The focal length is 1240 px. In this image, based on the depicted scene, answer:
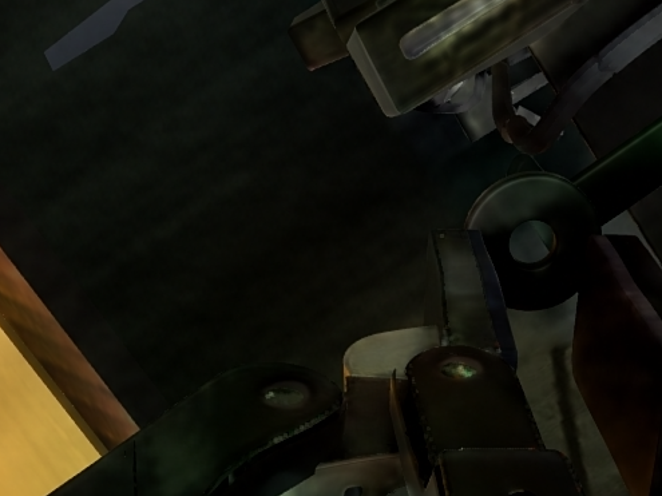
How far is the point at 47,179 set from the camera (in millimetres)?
1088

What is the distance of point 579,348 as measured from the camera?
0.171m

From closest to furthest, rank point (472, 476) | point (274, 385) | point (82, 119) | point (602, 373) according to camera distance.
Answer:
point (472, 476)
point (274, 385)
point (602, 373)
point (82, 119)

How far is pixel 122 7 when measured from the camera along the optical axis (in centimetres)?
105.4

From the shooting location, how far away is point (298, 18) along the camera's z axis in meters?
0.302

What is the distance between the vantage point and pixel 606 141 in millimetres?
241

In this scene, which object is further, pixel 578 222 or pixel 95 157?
pixel 95 157

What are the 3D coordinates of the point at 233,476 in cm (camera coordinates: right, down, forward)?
(-0.9, 2.2, 11.8)

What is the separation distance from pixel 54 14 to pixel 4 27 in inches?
1.76

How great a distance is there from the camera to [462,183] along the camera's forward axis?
110.2 centimetres

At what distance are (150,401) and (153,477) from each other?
1051 millimetres

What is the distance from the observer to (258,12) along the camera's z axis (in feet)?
3.478

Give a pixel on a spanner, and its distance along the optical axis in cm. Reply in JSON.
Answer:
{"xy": [598, 197], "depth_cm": 16.8}

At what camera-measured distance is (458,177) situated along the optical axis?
110.0 cm

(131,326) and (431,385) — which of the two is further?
(131,326)

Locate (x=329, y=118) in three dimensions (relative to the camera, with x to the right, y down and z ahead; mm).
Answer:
(-1, -114, 1084)

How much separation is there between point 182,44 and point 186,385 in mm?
311
